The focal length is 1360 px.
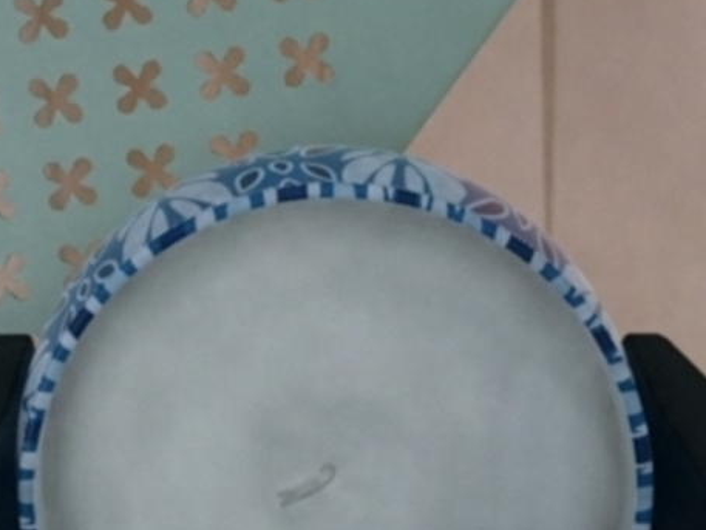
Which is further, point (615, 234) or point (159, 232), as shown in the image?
point (615, 234)

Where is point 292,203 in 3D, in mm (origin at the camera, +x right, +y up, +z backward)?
(-6, 6, -127)

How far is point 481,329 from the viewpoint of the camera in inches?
5.12

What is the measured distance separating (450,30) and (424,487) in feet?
0.244

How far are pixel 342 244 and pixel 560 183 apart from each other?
0.220m

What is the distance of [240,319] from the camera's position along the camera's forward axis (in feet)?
0.422

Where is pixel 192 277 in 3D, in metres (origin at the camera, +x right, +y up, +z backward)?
(-0.015, -0.001, -0.127)

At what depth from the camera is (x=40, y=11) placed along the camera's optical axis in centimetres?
32.7

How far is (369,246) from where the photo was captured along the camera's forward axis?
0.128 metres

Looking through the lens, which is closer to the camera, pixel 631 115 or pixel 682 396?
pixel 682 396

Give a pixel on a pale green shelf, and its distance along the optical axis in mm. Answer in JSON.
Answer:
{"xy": [399, 48], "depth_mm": 183}

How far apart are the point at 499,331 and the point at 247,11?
71 mm

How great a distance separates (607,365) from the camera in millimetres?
123

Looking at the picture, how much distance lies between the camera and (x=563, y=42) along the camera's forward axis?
0.337 meters

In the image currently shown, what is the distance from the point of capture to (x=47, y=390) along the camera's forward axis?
0.119 metres

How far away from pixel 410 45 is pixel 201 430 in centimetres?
7.4

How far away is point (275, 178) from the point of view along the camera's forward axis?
12.4 cm
